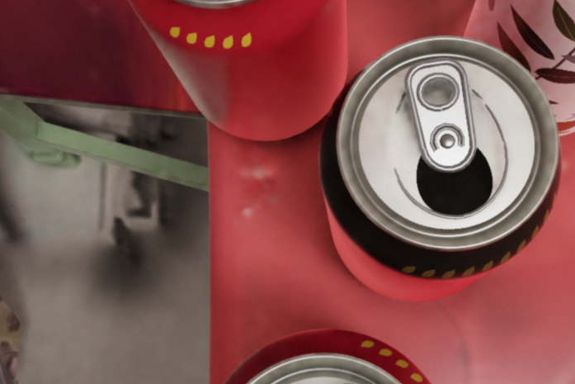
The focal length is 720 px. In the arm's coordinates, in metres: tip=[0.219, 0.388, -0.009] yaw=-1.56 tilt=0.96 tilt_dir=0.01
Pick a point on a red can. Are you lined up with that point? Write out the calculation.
Red can: pixel (404, 221)
Where the gripper would land if lowered straight down: (341, 355)
Gap right in the image: about 0.016 m
Gap up in the image: about 0.034 m
Image right, in the arm's axes = (cos(yaw), sin(yaw)) = (cos(-1.56), sin(-1.56)) = (0.011, -1.000)
Image up, in the arm's axes = (-sin(yaw), cos(yaw)) = (1.000, 0.011)
Move = gap right * image right + gap up * image up = 0.016 * (0.011, -1.000) + 0.034 * (1.000, 0.011) = (0.034, -0.016) m
Goal = tip + move = (0.219, 0.388) + (0.034, -0.016) = (0.253, 0.372) m
Length of the move = sqrt(0.034^2 + (-0.016)^2) = 0.038 m
Lined up (within 0.02 m)? 0.038 >= 0.02, so no
